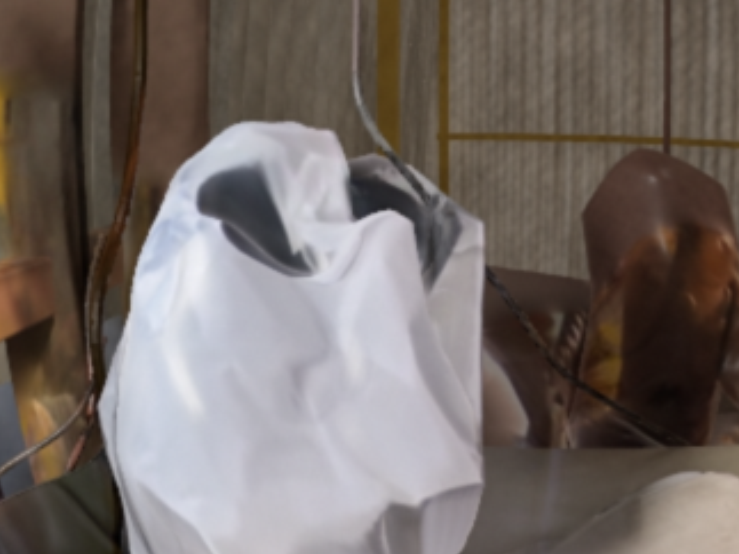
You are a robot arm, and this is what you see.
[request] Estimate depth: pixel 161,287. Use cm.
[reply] around 19.0 centimeters
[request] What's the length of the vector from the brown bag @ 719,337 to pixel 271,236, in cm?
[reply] around 38.8 centimeters
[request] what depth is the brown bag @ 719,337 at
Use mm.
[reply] around 444 millimeters
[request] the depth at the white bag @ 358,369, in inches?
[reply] around 7.6 inches
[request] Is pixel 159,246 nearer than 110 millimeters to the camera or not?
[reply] no
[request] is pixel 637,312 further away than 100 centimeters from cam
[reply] no
